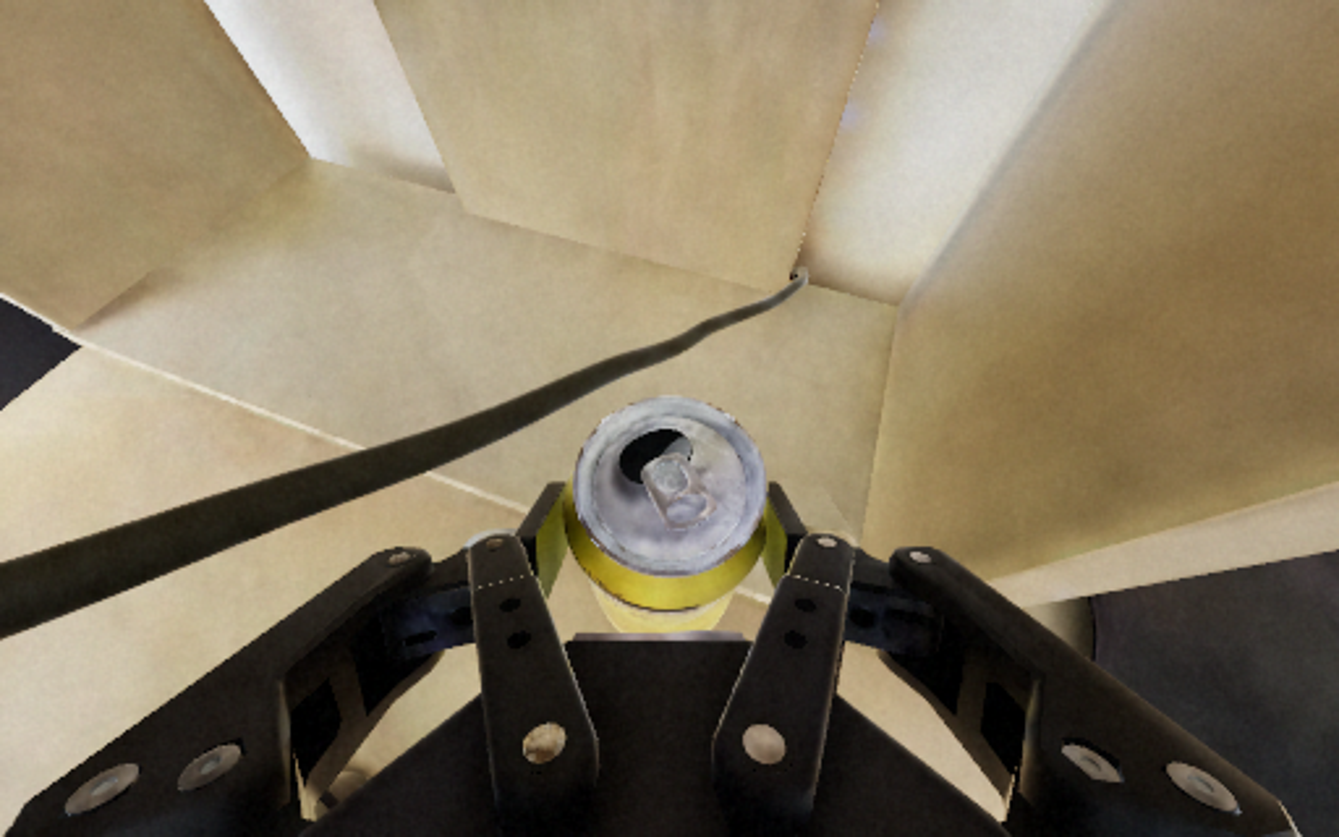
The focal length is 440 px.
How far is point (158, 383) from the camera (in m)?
0.332
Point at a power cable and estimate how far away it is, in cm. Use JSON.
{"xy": [134, 553], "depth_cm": 4.2}
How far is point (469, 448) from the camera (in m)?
0.073
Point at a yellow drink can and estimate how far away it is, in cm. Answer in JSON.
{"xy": [636, 493], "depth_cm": 12.5}
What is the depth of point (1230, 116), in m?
0.106
